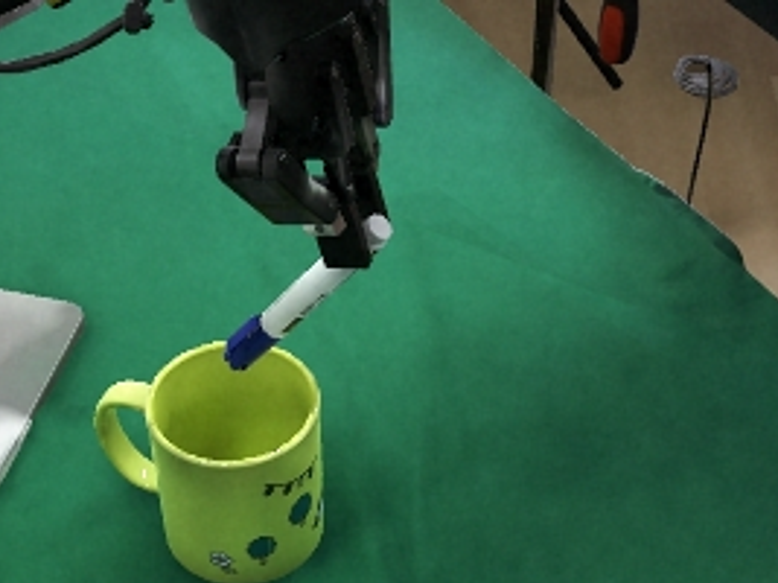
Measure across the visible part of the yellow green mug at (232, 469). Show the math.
True span: about 12.3 cm
Edge pixels: (182, 356), (280, 576)
Span in pixels = sqrt((280 - 182)^2 + (576 - 356)^2) = 241 px
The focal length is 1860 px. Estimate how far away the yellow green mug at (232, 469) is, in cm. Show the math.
Distance = focal length * true span / span in pixels = 1860 * 12.3 / 241 = 94.9 cm
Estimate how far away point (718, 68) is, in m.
2.463
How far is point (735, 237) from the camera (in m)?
2.259
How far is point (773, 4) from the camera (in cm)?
108.1
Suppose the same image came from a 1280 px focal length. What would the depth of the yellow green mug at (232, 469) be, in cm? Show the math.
Distance = focal length * true span / span in pixels = 1280 * 12.3 / 241 = 65.3 cm
